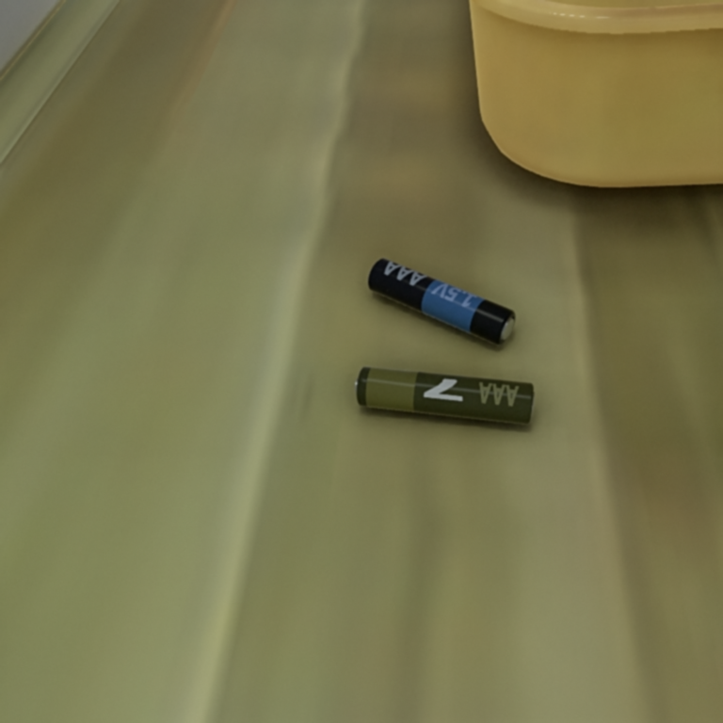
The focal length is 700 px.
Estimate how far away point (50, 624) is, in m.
0.15
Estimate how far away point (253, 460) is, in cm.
17.7
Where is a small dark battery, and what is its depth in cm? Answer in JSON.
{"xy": [382, 389], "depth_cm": 17.6}
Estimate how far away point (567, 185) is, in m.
0.23
